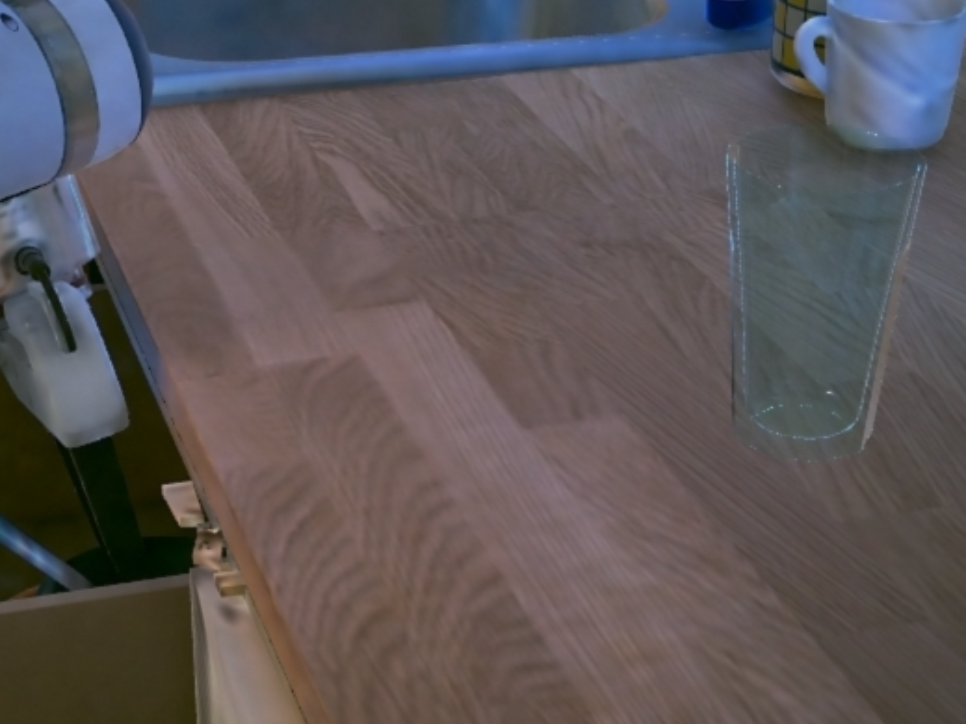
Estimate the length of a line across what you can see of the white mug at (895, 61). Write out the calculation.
Physical size ≈ 9.9 cm
Endpoints: (795, 39), (958, 75)
Apparent size = √((958 − 795)² + (75 − 39)²) = 167 px
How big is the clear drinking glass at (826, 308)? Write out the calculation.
Physical size ≈ 15.0 cm
Endpoints: (826, 124), (826, 459)
Apparent size = 459 − 124 = 335 px
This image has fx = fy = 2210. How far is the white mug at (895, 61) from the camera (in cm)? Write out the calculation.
Distance from the camera = focal length × physical size ÷ apparent size = 2210 × 9.9 ÷ 167 = 131.0 cm
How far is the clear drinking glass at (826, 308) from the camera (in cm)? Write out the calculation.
Distance from the camera = focal length × physical size ÷ apparent size = 2210 × 15.0 ÷ 335 = 99.0 cm
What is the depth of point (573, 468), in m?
0.979
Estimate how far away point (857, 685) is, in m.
0.828
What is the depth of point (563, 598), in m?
0.884
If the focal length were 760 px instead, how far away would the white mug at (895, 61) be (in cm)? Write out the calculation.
Distance from the camera = focal length × physical size ÷ apparent size = 760 × 9.9 ÷ 167 = 45.1 cm
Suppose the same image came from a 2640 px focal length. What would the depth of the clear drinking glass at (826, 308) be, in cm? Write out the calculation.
Distance from the camera = focal length × physical size ÷ apparent size = 2640 × 15.0 ÷ 335 = 118.2 cm
